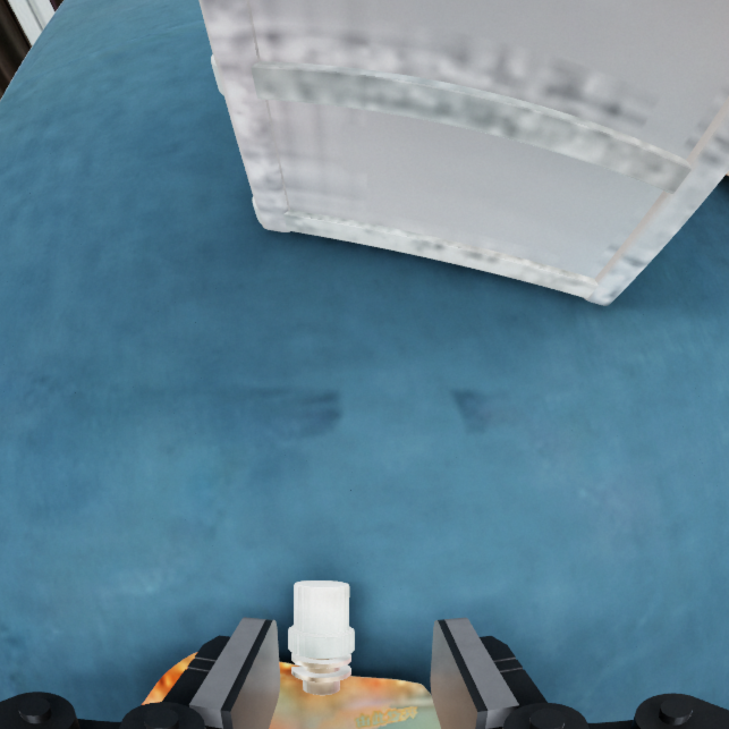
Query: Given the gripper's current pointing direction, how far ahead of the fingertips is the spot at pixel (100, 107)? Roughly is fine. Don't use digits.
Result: Nine centimetres
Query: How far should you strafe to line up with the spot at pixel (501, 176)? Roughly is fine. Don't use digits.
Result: Right four centimetres
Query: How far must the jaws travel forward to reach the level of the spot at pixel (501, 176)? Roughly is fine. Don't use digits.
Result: Two centimetres
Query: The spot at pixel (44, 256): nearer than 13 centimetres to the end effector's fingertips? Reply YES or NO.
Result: NO
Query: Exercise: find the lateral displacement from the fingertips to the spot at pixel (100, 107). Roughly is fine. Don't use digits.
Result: Left fifteen centimetres
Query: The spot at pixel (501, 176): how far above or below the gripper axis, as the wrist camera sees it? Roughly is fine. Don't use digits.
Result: Up twelve centimetres
